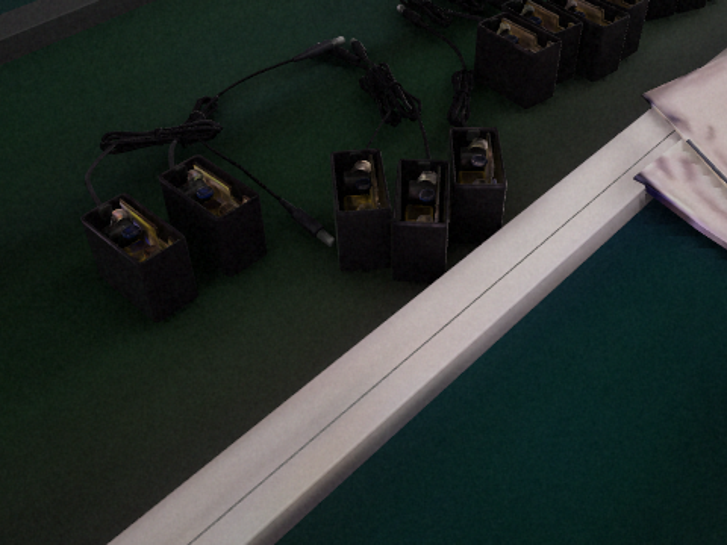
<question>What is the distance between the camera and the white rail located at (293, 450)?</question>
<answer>About 323 mm from the camera.</answer>
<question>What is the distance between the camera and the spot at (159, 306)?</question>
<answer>About 387 mm from the camera.</answer>
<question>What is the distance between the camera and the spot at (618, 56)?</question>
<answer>About 536 mm from the camera.</answer>
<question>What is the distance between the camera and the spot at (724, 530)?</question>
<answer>About 312 mm from the camera.</answer>
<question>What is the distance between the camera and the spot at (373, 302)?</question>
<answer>About 402 mm from the camera.</answer>
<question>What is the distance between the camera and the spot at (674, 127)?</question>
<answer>About 462 mm from the camera.</answer>
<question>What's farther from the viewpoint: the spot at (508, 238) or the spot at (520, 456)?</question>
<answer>The spot at (508, 238) is farther.</answer>
